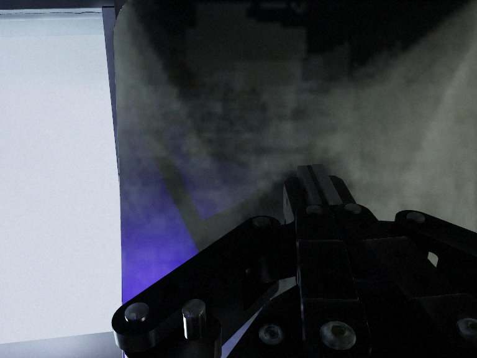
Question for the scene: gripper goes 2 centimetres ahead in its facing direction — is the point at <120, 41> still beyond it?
yes
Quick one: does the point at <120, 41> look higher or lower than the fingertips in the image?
higher
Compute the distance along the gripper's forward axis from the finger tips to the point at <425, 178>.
0.8 centimetres
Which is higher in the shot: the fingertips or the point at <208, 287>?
the fingertips
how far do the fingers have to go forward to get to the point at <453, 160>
1.3 centimetres
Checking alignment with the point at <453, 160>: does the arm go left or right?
right
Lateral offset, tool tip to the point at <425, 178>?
right by 5.6 centimetres
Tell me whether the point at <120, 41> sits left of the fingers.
yes
